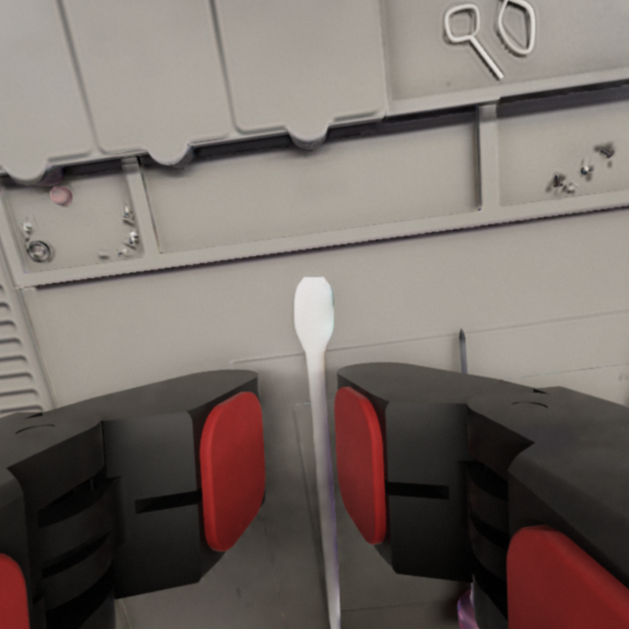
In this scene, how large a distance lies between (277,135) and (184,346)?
7.8 centimetres

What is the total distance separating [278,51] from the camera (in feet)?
0.38

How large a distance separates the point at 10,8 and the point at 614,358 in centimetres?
21.7

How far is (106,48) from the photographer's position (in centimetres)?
11.5

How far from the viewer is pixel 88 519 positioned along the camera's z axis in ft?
0.24

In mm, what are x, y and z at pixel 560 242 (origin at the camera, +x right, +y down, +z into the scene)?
(82, -24, 138)

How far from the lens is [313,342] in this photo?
0.479 ft

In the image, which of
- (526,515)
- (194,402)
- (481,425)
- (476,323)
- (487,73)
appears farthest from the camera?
(476,323)

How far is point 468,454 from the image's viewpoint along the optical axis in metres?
0.09

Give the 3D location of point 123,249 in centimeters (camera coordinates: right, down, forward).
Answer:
(-6.4, -2.2, 14.0)

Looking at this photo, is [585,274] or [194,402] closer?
[194,402]

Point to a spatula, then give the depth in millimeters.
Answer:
[310, 326], 145 millimeters

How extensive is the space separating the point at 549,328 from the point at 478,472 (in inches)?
3.48

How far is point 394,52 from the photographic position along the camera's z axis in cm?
12.4

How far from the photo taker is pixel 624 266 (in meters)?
0.14

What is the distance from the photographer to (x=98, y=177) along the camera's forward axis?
13.4 centimetres

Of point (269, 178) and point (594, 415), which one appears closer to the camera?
point (594, 415)

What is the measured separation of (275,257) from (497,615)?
4.26 inches
